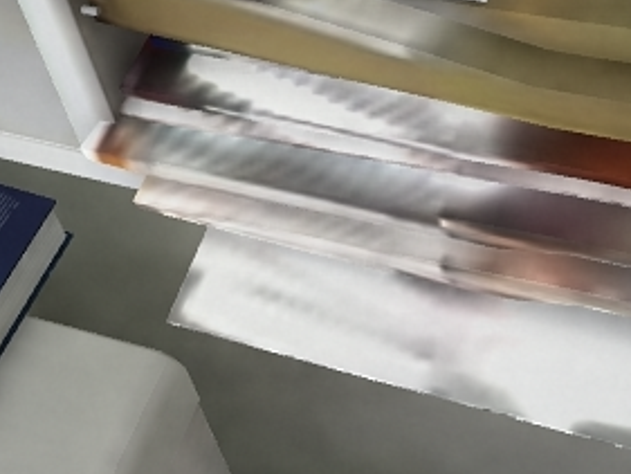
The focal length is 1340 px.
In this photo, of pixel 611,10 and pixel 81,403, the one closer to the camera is pixel 611,10.
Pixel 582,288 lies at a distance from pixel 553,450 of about 0.870 meters.
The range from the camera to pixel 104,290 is 1.270 meters.
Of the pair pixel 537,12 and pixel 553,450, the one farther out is pixel 553,450.
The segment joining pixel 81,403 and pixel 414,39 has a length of 0.547 meters.
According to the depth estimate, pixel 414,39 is 0.353 meters from the camera.
